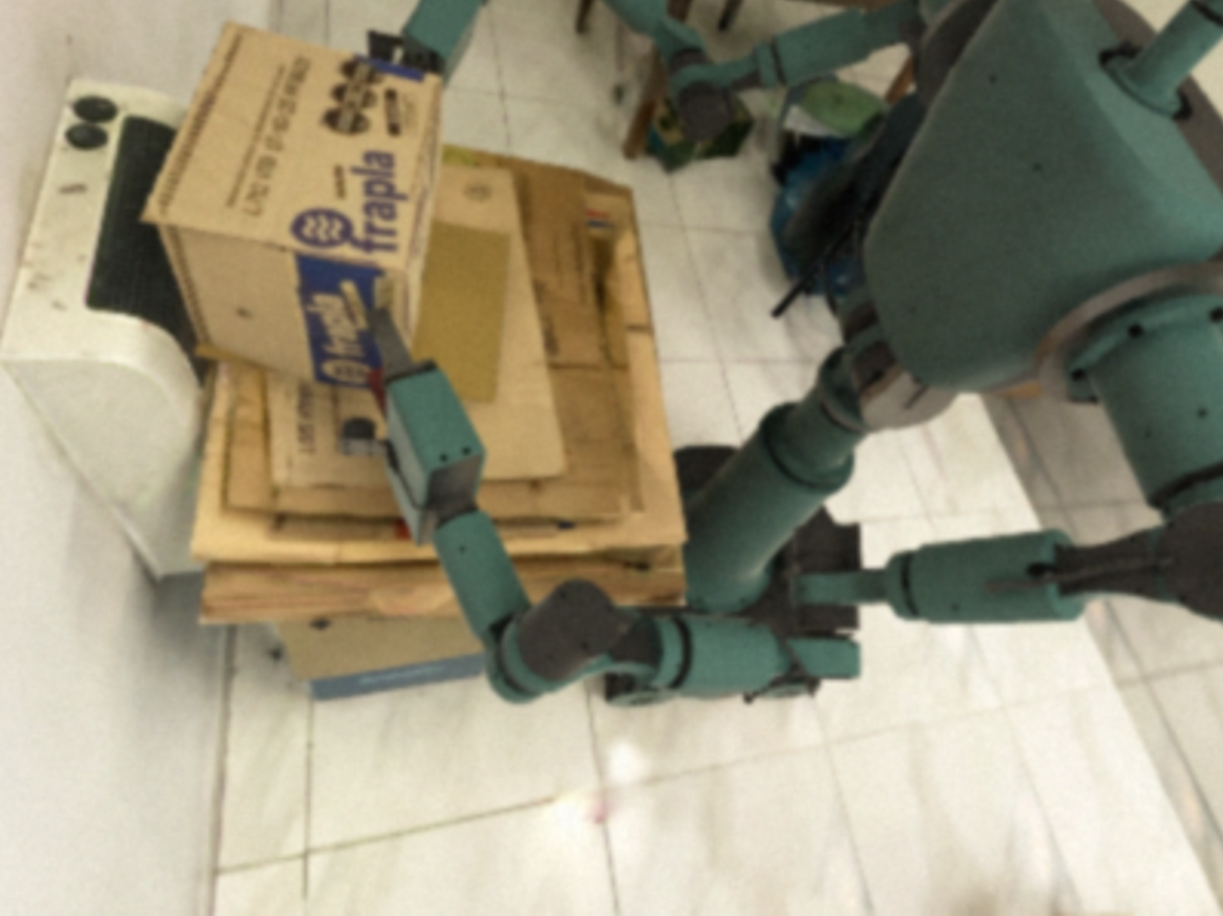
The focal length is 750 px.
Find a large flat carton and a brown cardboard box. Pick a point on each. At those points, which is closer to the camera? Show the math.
Large flat carton: pixel (662, 505), depth ≈ 86.2 cm
Brown cardboard box: pixel (262, 213), depth ≈ 54.6 cm
Depths: 54.6 < 86.2
Closer: brown cardboard box
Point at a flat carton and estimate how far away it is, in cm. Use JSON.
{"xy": [566, 339], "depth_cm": 87.4}
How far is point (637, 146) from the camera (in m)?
2.317
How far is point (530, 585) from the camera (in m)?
0.807
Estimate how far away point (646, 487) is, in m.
0.864
